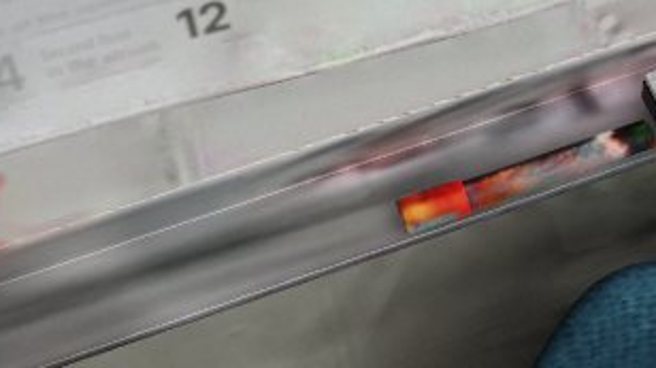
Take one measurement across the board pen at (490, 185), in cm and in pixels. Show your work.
Real span ≈ 14.5 cm
Edge pixels: (400, 217), (651, 130)
Span in the image = √((651 − 400)² + (217 − 130)²) = 266 px
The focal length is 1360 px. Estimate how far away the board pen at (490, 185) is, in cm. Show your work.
Distance = focal length × real span / span in the image = 1360 × 14.5 / 266 = 74.1 cm
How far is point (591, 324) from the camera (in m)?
0.752
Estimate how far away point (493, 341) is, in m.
1.056
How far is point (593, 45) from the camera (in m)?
0.745
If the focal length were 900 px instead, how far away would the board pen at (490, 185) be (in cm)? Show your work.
Distance = focal length × real span / span in the image = 900 × 14.5 / 266 = 49.1 cm
